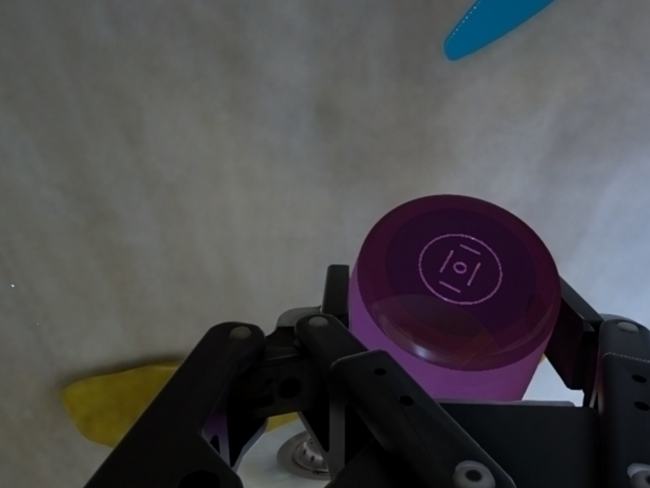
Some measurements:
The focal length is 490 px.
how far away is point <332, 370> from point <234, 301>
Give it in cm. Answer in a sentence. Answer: A straight line from point <234, 301> to point <332, 370> would be 17.3 centimetres long.
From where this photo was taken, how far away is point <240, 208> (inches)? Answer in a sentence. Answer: The camera is separated from point <240, 208> by 8.7 inches.
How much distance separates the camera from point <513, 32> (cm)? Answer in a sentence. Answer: The z-distance from the camera to point <513, 32> is 17.1 centimetres.
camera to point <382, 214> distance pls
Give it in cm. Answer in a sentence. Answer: From where the picture was taken, point <382, 214> is about 22.8 centimetres away.
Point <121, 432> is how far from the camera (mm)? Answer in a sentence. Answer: Point <121, 432> appears at a camera distance of 322 millimetres.
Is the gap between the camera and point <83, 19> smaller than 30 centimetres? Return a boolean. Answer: True
